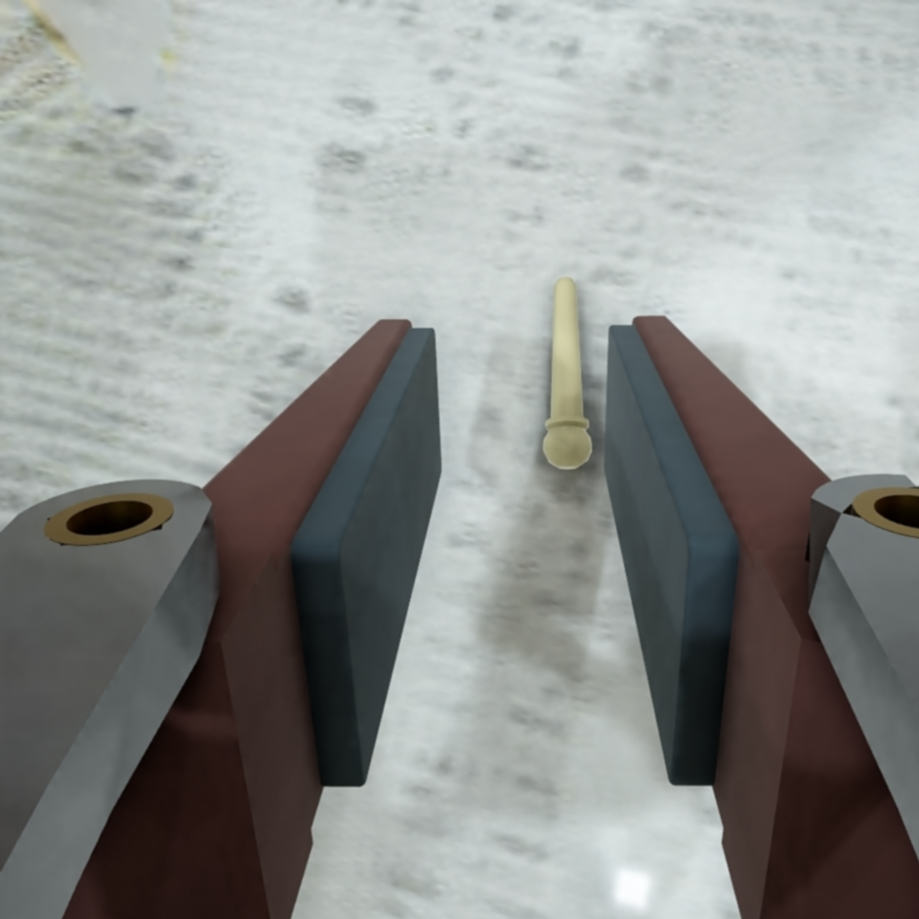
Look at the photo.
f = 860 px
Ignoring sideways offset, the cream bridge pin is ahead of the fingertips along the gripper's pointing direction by 0.015 m.
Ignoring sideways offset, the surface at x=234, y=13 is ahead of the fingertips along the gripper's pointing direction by 0.059 m.
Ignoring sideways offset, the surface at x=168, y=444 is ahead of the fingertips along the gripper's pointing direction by 0.023 m.
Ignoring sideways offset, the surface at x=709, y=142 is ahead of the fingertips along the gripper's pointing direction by 0.047 m.
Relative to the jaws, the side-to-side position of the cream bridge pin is 0.007 m to the right.
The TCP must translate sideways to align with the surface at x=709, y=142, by 0.029 m to the right.
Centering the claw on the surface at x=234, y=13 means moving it 0.049 m to the left and 0.049 m up.
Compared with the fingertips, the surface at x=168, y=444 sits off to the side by 0.056 m to the left.
